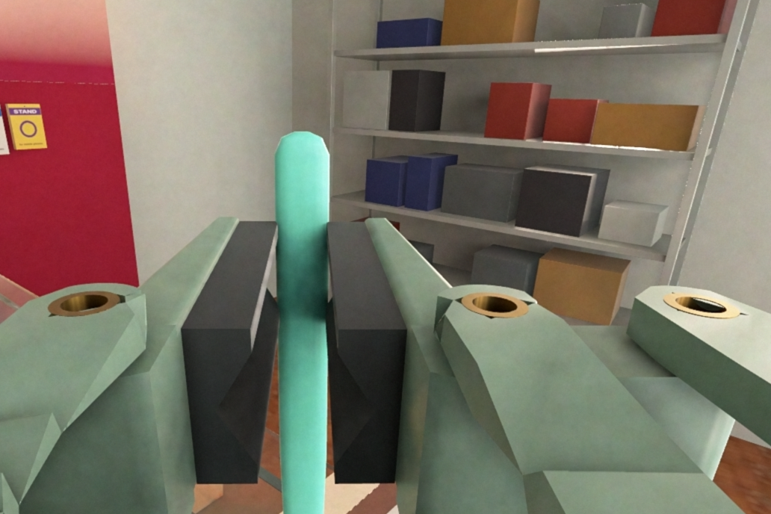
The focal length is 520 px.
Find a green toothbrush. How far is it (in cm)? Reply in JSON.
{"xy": [306, 474], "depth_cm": 12.3}
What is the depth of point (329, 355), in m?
0.088
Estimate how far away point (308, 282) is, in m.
0.104
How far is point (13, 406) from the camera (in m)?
0.034
